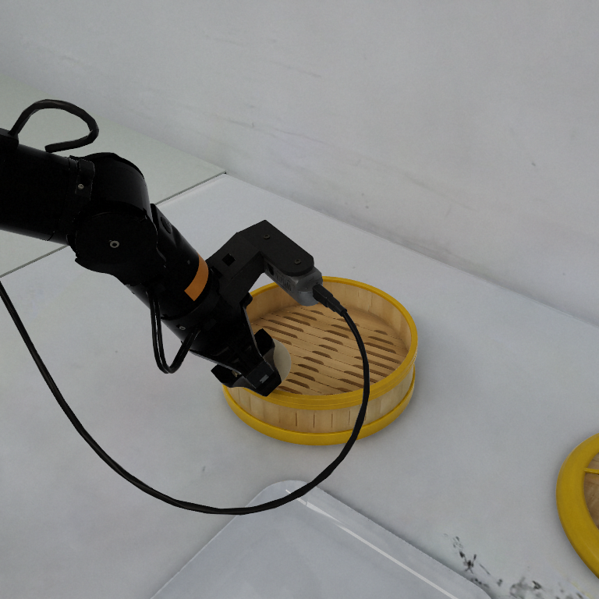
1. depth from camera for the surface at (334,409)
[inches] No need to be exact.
26
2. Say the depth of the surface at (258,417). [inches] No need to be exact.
27
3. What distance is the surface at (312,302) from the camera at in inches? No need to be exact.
21
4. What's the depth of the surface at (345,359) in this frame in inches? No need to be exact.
30
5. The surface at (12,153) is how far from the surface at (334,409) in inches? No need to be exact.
15
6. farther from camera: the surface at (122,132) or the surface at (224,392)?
surface at (122,132)
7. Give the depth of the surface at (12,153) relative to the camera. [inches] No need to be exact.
17
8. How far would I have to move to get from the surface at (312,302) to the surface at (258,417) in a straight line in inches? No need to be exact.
8
